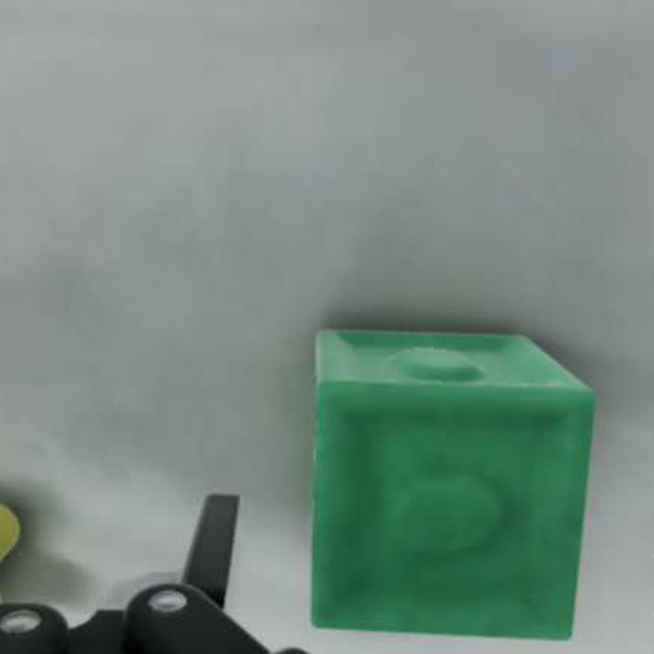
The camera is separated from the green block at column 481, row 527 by 6.5 inches.
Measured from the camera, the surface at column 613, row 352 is 8.5 inches away.
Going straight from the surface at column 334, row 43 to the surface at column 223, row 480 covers 4.7 inches.
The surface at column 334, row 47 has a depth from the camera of 7.8 inches.
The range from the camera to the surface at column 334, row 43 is 7.8 inches.
